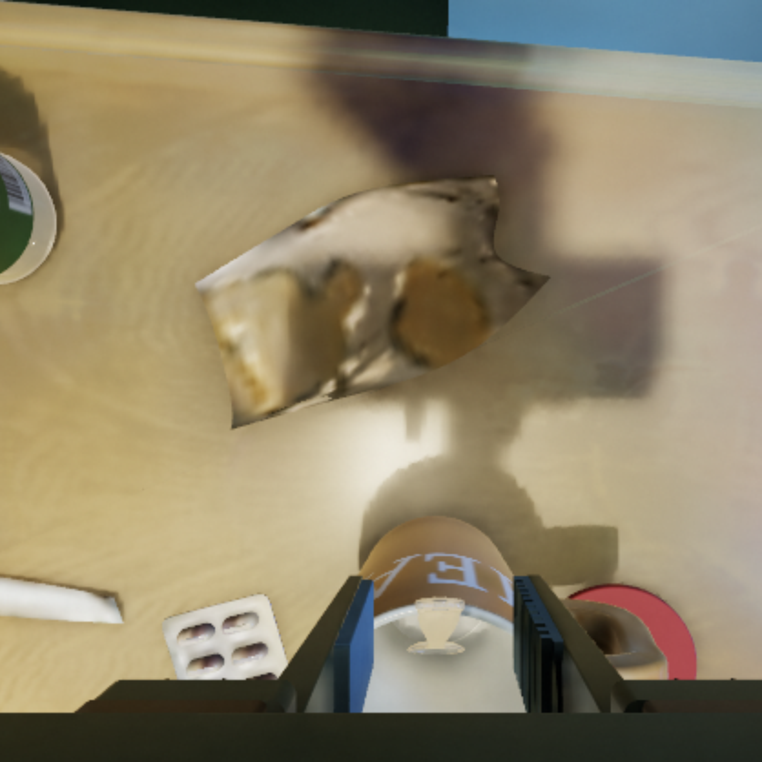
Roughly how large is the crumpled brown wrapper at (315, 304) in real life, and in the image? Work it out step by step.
Physical size: about 13.8 cm
Opposite edges: (215, 333), (496, 253)
Apparent size = sqrt((496 - 215)^2 + (333 - 253)^2) = 292 px
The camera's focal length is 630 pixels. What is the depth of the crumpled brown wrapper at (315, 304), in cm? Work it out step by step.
Depth = focal length * physical size / apparent size = 630 * 13.8 / 292 = 29.8 cm
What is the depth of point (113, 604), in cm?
32.3
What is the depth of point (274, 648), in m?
0.329
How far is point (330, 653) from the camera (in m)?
0.115
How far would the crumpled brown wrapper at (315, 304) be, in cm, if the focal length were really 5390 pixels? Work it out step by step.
Depth = focal length * physical size / apparent size = 5390 * 13.8 / 292 = 254.7 cm
